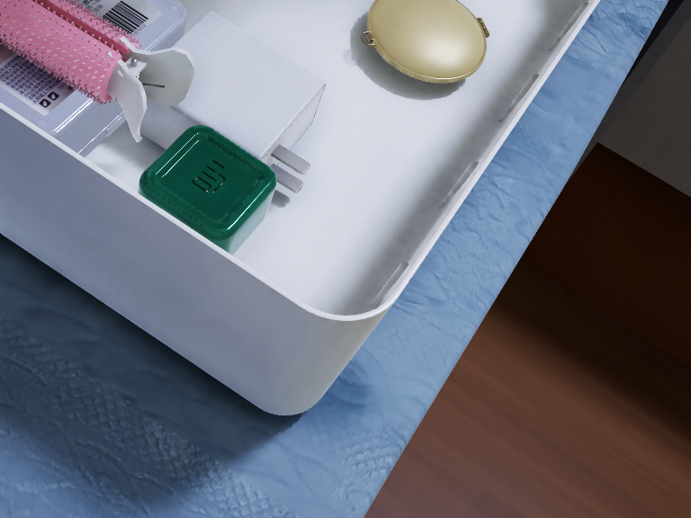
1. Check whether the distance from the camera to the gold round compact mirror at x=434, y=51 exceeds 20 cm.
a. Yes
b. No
a. Yes
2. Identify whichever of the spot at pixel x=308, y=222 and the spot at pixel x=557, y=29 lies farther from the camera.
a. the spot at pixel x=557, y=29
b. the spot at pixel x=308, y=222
a. the spot at pixel x=557, y=29
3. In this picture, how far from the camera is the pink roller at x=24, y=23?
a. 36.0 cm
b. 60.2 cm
a. 36.0 cm
